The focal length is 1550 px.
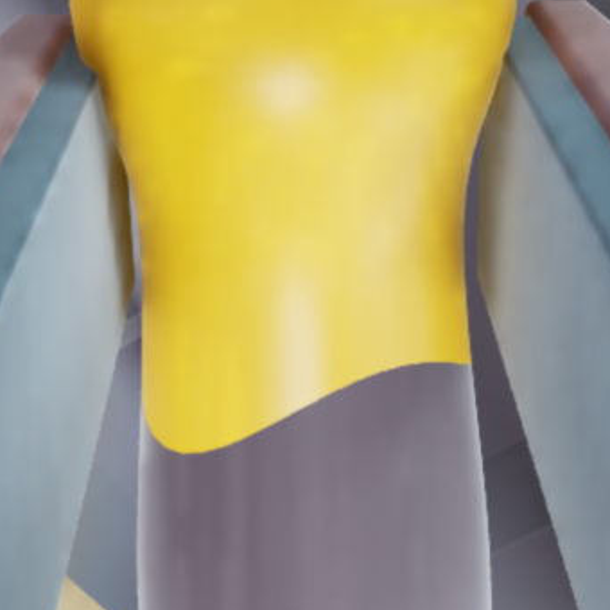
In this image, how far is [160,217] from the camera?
0.101 metres

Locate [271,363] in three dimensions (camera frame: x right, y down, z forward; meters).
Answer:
(-0.002, 0.004, 0.103)

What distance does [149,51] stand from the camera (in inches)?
3.55

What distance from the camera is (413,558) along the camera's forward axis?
113mm

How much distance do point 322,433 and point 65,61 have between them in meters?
0.030

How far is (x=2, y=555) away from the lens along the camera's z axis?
62 mm

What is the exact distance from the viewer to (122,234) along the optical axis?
0.107 metres

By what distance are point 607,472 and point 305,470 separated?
4.2 cm

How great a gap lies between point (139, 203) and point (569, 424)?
3.9cm

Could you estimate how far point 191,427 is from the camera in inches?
4.29

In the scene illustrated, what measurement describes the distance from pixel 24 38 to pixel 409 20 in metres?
0.027

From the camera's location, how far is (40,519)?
0.071m

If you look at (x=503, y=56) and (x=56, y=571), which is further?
(x=503, y=56)

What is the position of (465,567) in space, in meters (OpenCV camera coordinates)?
(0.012, 0.020, 0.119)

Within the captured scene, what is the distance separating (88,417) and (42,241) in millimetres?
18

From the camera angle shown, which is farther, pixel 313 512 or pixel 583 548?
pixel 313 512

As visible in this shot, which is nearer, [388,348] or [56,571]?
[56,571]

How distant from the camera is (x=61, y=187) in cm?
8.0

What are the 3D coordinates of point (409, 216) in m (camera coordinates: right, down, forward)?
(0.007, -0.006, 0.099)

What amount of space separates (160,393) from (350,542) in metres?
0.017

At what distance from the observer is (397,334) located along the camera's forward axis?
0.341ft
